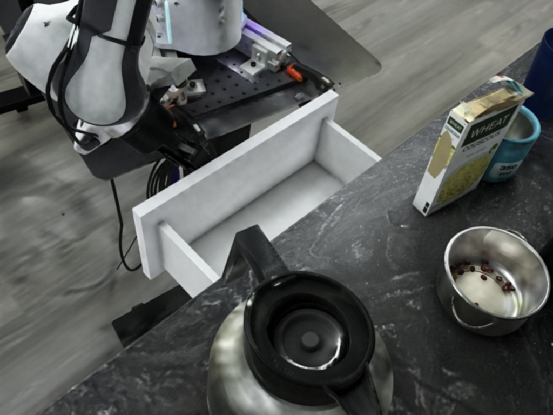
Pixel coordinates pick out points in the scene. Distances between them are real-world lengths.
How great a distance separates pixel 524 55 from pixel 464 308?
1.864ft

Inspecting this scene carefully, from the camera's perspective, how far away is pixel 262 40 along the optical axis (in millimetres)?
1035

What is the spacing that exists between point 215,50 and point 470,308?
0.619 meters

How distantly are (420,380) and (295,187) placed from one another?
455mm

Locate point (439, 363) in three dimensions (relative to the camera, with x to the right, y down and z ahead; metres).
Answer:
(0.176, 0.169, 0.611)

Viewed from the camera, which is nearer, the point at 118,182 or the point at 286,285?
the point at 286,285

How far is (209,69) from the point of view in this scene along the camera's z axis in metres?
1.037

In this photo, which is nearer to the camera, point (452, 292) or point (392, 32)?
point (452, 292)

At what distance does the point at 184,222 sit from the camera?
2.753 ft

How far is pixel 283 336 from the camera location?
467 mm

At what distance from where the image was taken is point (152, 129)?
77.7cm

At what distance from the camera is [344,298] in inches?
18.53

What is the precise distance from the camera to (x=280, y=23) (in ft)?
3.856

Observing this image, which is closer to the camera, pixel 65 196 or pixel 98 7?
pixel 98 7

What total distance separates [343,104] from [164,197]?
149.3cm

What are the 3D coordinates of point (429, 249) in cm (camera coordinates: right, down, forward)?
(19.1, 5.2, 70.4)

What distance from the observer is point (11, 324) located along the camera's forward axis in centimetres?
149.8
